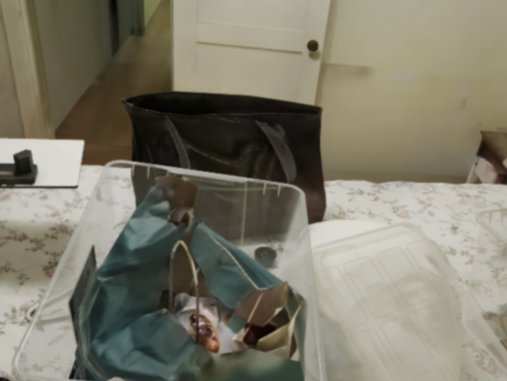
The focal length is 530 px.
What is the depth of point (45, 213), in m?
1.309
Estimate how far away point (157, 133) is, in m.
1.206
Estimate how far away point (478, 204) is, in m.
1.567
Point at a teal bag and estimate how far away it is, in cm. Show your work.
Pixel: (220, 296)
Edges: (94, 277), (301, 293)
Size in pixels = sqrt((301 - 94)^2 + (293 - 277)^2) = 208 px
True size ≈ 28.3 cm
Distance = focal length * true size / size in pixels = 530 * 28.3 / 208 = 72.1 cm
